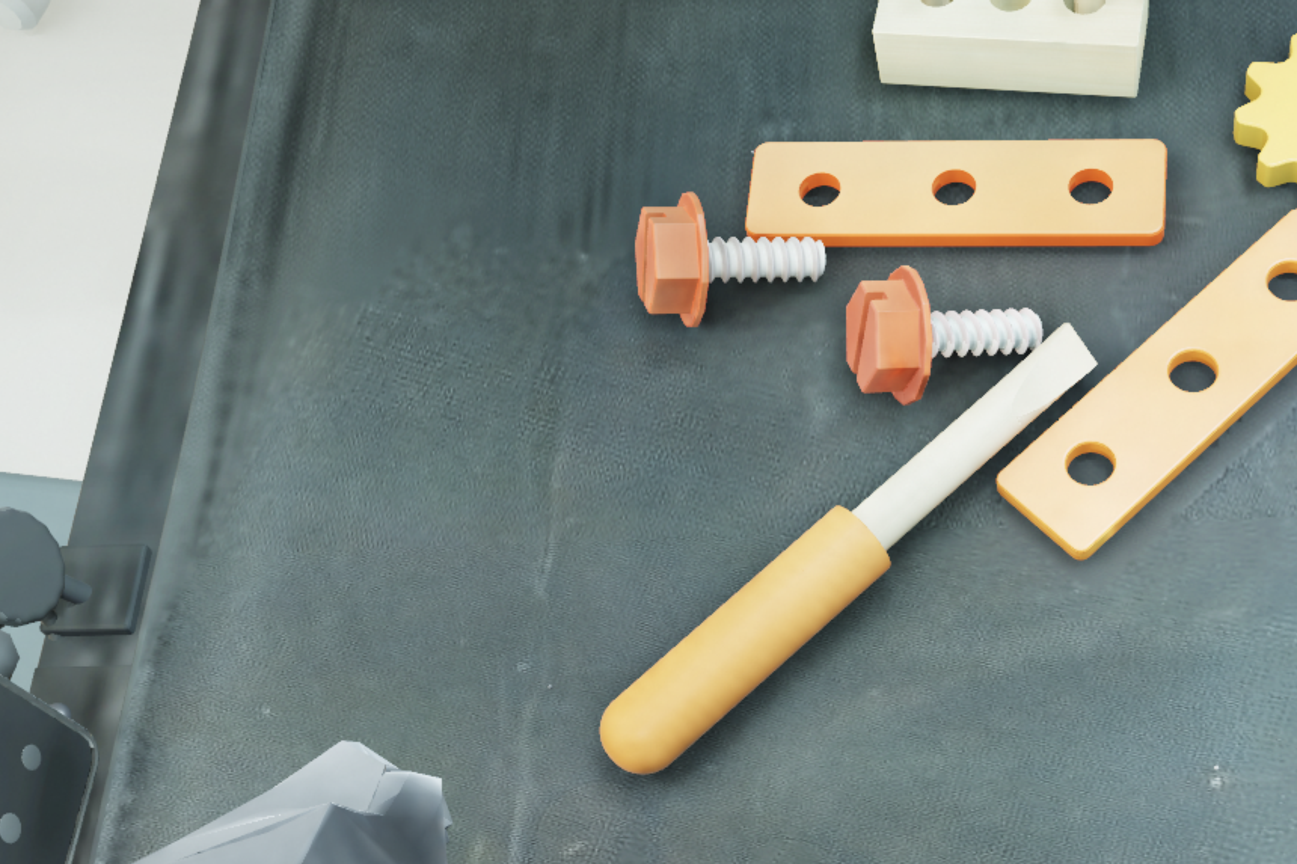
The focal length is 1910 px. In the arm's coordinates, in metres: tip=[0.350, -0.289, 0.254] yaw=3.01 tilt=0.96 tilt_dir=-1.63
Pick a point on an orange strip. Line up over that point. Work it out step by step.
Orange strip: pixel (1140, 441)
Where the gripper would land: below the image
Offset right in the image ≈ 0.030 m
Offset up in the image ≈ 0.199 m
Image right, in the arm's axes = (cos(yaw), sin(yaw)) = (cos(3.01), sin(3.01)) = (-0.991, 0.131)
Image up, in the arm's axes = (-sin(yaw), cos(yaw)) = (-0.131, -0.991)
Move = offset right × image right + offset up × image up = 0.030 × (-0.991, 0.131) + 0.199 × (-0.131, -0.991) = (-0.056, -0.193) m
New position = tip + move = (0.350, -0.289) + (-0.056, -0.193) = (0.294, -0.482) m
Length of the move = √((-0.056)² + (-0.193)²) = 0.201 m
Lined up before the move (within 0.02 m)? 0.201 ≥ 0.02, so no
